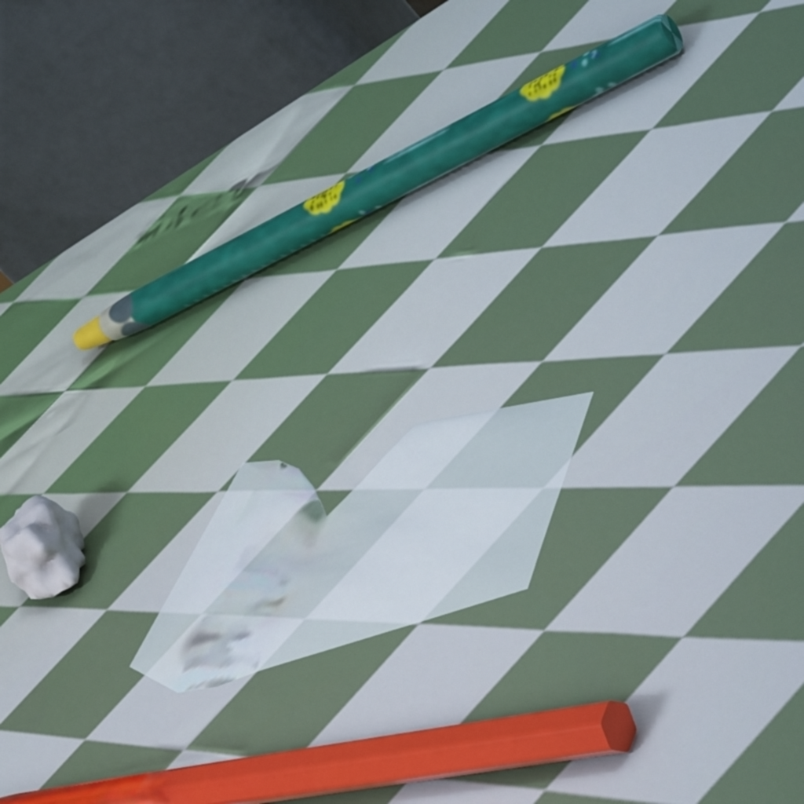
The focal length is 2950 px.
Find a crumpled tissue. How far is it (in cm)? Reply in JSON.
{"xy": [44, 569], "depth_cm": 62.0}
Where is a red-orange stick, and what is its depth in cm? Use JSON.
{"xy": [279, 769], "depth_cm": 51.0}
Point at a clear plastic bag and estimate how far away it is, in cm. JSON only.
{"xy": [440, 549], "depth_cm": 53.2}
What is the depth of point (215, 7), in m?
1.010
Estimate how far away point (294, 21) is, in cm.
101.7
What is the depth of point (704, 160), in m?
0.577
